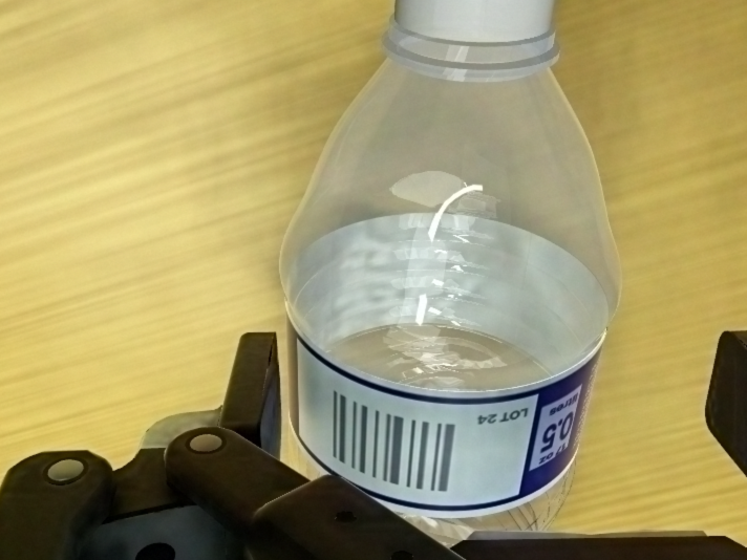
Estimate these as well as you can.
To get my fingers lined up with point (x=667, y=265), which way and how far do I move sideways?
5.1 cm right
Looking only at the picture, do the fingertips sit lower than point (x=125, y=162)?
yes
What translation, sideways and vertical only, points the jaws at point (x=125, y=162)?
8.0 cm left; 3.3 cm up
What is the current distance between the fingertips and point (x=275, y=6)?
about 8.2 cm
